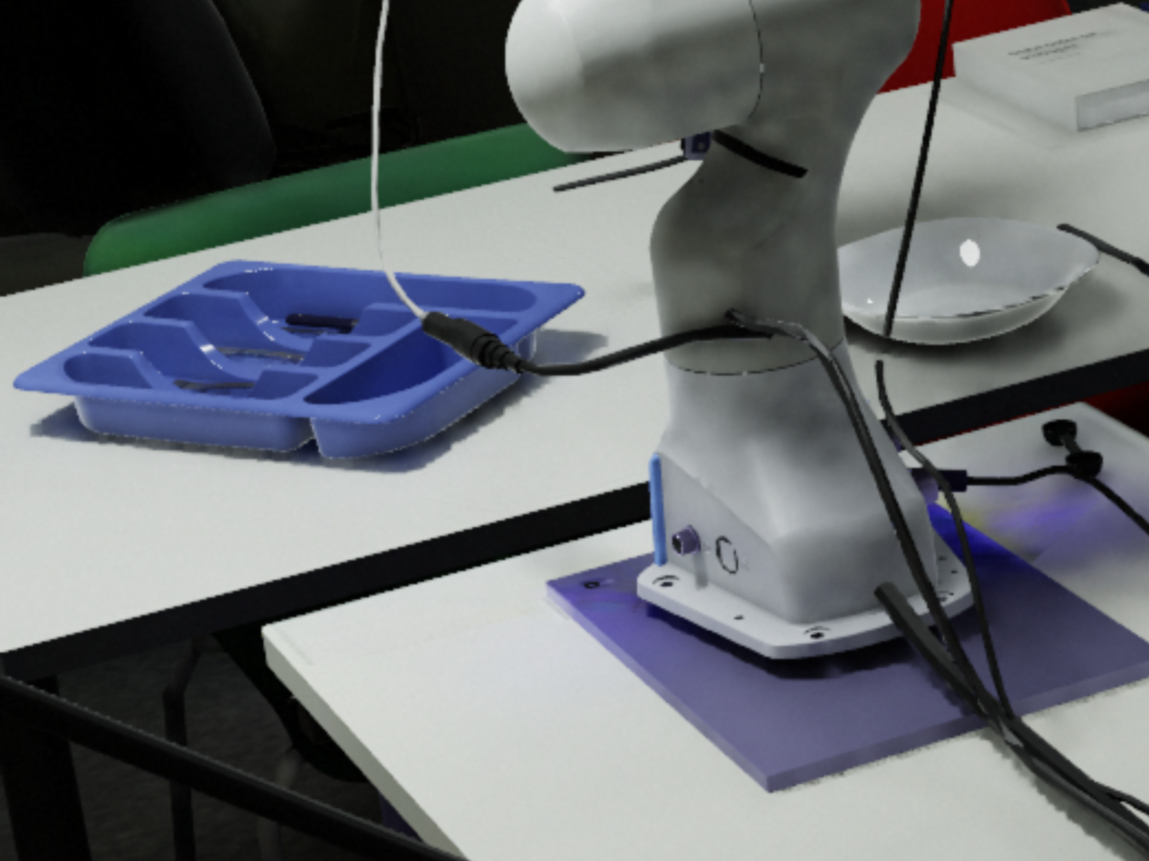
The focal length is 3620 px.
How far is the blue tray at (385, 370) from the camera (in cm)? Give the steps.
True size ≈ 35.1 cm
Edges: (79, 341), (518, 378)
Size in pixels = √((518 - 79)² + (378 - 341)²) = 441 px
Distance from the camera = focal length × true size / size in pixels = 3620 × 35.1 / 441 = 288.1 cm
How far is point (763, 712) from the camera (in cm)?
204.1
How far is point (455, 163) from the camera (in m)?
3.226
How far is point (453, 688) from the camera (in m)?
2.144
